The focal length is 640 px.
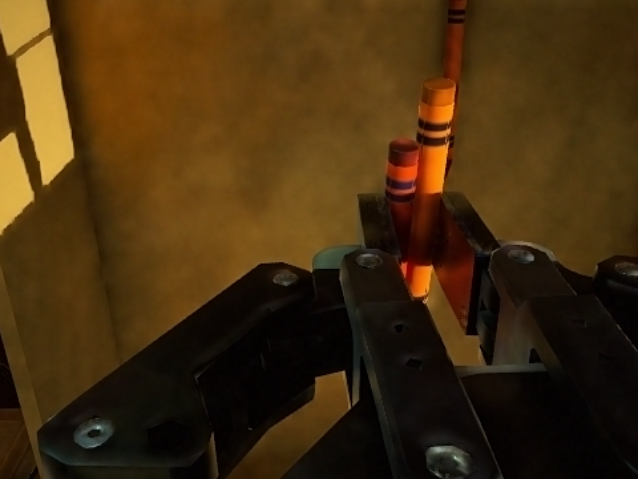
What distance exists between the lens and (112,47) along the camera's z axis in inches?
12.00

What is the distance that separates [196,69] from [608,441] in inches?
10.75

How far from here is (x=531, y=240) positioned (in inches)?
14.17

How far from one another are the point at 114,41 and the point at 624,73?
24.9 cm

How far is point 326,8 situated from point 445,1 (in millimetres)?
56

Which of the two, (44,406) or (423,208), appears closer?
(423,208)

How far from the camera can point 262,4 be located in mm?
300

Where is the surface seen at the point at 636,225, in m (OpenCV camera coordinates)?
(0.175, -0.008, 0.359)

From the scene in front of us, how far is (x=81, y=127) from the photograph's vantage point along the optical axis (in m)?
0.321

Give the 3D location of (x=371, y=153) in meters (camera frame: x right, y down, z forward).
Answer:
(0.027, -0.044, 0.334)

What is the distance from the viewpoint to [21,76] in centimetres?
25.9

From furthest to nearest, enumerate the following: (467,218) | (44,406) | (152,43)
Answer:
(152,43), (44,406), (467,218)

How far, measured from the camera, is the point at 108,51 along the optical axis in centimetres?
30.5

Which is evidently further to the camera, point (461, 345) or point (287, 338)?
point (461, 345)

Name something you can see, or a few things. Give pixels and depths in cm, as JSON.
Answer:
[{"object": "orange crayon", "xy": [427, 197], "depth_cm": 16.1}]

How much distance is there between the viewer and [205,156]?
330 millimetres

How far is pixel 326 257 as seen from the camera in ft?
0.461

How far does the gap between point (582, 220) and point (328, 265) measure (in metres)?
0.261
